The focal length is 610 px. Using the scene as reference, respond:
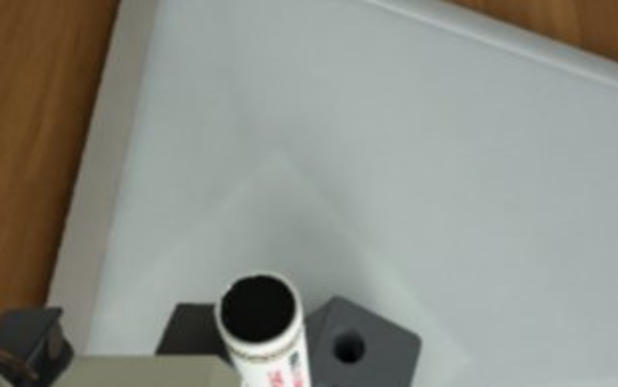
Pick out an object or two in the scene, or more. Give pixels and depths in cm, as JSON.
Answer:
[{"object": "white whiteboard marker", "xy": [268, 332], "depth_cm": 11.8}]

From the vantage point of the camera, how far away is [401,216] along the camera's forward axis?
1.118ft

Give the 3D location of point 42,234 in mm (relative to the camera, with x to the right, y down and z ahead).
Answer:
(-120, 19, 273)

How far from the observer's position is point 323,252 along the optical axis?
313 mm

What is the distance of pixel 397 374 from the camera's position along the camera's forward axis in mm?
261

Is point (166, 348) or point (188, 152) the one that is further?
point (188, 152)

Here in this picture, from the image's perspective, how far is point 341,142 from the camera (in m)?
0.35

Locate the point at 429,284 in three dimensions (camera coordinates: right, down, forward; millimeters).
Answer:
(65, 50, 328)

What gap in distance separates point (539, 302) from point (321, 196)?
14.3cm

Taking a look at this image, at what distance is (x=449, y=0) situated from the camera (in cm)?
44.4

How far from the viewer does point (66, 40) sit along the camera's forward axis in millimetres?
319

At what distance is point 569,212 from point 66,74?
0.31 m

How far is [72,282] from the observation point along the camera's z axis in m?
0.26

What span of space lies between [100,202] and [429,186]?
0.18 m

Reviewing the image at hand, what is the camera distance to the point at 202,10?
35.1 cm

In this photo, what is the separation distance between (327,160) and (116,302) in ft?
0.45
